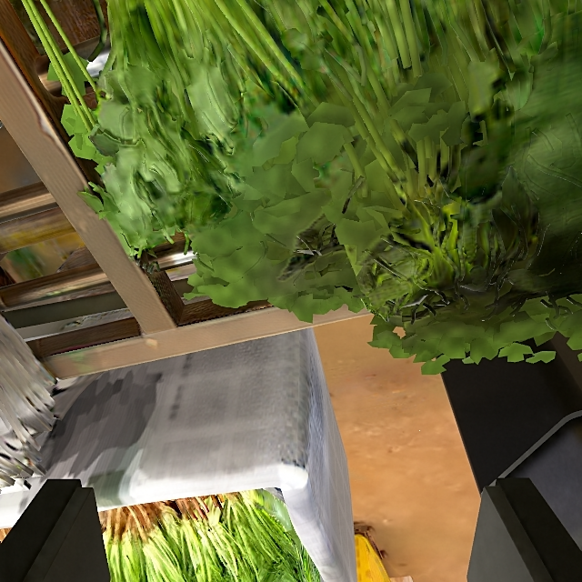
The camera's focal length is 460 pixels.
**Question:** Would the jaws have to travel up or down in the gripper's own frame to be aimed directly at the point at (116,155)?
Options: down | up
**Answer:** up

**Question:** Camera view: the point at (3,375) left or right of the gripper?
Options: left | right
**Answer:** left

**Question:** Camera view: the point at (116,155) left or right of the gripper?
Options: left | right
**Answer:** left

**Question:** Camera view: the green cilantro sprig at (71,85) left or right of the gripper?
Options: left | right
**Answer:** left

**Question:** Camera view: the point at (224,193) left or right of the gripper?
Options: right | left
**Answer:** left

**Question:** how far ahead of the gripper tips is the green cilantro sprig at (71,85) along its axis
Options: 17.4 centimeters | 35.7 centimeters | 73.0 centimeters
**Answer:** 17.4 centimeters

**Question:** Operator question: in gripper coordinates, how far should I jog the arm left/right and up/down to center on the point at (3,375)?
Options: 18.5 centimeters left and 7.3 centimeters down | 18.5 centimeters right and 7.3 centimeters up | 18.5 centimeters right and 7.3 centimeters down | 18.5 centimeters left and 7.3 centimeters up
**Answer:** 18.5 centimeters left and 7.3 centimeters down

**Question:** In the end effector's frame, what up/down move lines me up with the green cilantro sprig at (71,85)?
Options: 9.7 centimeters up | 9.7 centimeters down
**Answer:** 9.7 centimeters up

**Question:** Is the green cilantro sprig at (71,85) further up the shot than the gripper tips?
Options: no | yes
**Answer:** yes

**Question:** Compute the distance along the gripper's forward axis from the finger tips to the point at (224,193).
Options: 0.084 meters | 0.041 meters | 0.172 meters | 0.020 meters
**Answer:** 0.172 meters

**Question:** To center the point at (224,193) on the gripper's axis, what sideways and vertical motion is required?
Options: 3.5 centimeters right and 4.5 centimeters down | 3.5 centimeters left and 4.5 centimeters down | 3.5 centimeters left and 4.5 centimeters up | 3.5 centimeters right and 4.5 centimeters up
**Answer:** 3.5 centimeters left and 4.5 centimeters up

